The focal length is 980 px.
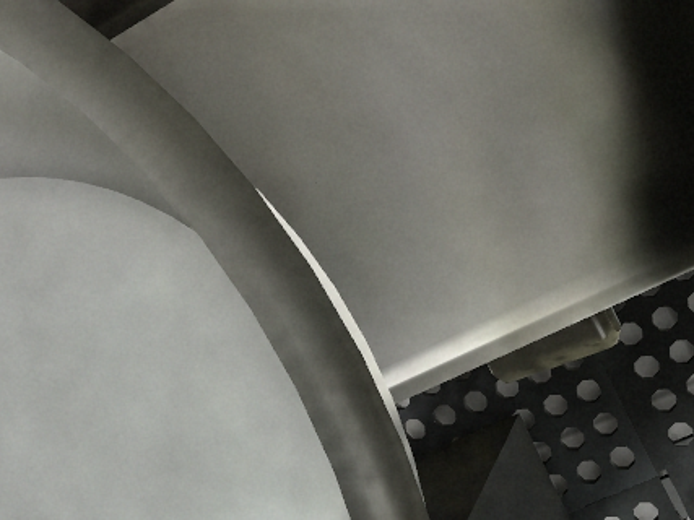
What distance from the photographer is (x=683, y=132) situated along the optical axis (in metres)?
0.13

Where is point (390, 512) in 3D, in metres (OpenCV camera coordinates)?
(0.003, 0.019, 0.075)

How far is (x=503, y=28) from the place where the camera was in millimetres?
137

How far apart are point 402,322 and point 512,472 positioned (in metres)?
0.67

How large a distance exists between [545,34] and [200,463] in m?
0.08

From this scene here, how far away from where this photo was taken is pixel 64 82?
3.14 inches

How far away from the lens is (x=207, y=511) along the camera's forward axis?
0.14 metres

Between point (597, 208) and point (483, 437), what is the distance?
764 mm

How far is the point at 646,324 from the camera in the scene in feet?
2.89

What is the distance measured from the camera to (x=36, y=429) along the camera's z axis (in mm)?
145

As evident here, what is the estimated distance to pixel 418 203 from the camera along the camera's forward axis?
5.61 inches

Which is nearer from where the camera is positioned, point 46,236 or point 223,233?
point 223,233

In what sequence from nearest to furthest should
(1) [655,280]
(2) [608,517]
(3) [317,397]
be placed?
(3) [317,397] < (1) [655,280] < (2) [608,517]

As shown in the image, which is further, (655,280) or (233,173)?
(655,280)

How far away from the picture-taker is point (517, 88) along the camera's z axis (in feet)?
0.45

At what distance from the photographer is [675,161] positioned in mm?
132

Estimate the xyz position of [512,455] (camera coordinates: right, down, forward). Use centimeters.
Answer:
(13.9, 16.4, 81.2)

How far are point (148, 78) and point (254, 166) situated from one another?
71 mm

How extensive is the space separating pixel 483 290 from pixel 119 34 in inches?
2.73

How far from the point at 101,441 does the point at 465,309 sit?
0.185 ft

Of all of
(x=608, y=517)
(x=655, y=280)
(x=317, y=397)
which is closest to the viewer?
(x=317, y=397)

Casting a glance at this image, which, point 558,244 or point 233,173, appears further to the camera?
point 558,244

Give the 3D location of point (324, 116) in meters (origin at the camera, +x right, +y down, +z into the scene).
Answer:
(-0.003, -0.021, 0.146)
